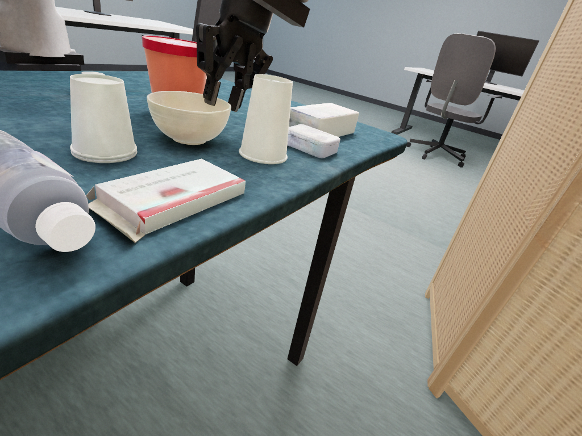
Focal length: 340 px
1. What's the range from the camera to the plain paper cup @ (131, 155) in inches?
17.0
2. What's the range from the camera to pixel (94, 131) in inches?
15.3
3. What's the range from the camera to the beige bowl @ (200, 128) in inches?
18.6
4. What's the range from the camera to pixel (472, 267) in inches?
42.1
